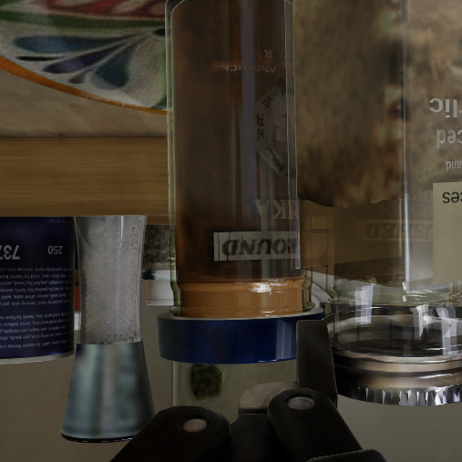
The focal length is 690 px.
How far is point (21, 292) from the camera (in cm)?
45.7
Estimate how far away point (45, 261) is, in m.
0.468
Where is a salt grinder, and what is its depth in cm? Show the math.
Pixel: (97, 249)
Endpoints: (78, 280), (142, 280)
Size in the image = 142 − 78 = 64 px
Real size ≈ 4.3 cm
Depth = focal length × real size / size in the image = 690 × 4.3 / 64 = 46.4 cm
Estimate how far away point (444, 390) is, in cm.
14.7
